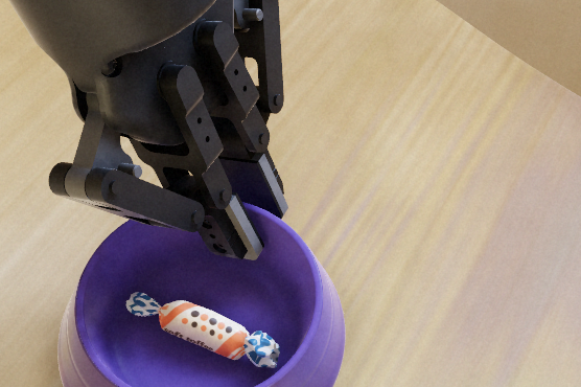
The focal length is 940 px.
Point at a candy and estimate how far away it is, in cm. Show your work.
Position in the image: (260, 345)
Endpoints: (130, 297), (277, 358)
Apparent span = sqrt((277 - 130)^2 + (358 - 297)^2) = 159 px
True span ≈ 6.8 cm
Distance from the camera = focal length * true span / apparent span = 940 * 6.8 / 159 = 40.2 cm
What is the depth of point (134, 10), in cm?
30.2
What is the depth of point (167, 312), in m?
0.396
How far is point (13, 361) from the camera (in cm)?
41.4
